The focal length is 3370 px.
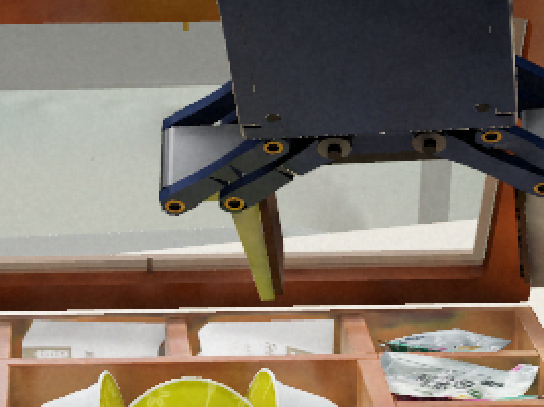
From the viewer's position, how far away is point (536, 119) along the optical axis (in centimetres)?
103.2

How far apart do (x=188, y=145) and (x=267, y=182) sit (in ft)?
0.11

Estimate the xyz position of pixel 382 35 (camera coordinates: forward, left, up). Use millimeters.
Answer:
(955, -31, 48)

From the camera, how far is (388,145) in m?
1.01

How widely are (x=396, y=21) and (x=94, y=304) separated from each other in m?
0.31

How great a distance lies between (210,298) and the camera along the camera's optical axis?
1.23 m

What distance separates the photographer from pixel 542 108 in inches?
40.71

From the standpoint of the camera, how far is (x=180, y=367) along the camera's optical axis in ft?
3.83

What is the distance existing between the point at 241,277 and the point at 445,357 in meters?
0.09

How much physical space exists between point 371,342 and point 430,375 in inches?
1.54

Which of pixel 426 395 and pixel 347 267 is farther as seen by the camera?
pixel 347 267

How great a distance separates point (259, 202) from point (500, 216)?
0.573ft

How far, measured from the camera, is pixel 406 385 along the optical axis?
1152 millimetres

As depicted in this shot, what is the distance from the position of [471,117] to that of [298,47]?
6.0 cm

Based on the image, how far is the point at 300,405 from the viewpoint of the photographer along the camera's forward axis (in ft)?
3.73

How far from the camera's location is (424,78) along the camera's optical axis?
97.1 cm

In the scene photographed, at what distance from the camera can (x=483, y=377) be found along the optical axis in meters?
1.16

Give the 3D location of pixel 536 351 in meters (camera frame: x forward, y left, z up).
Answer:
(1.180, -0.093, -0.052)

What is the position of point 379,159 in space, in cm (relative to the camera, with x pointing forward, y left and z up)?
(102.0, -3.3, 1.3)
